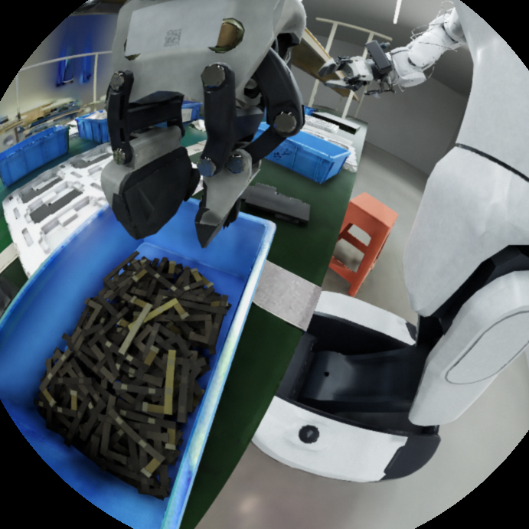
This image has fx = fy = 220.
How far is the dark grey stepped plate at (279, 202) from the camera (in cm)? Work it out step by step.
True size ≈ 8.2 cm
Opposite edges: (250, 193), (309, 211)
Size in pixels = √((309 - 250)² + (211 - 193)²) = 62 px
Depth = focal length × true size / size in pixels = 220 × 8.2 / 62 = 29.1 cm
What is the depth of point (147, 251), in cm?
17.9
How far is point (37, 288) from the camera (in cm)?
7.0
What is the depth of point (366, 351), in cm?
63.8
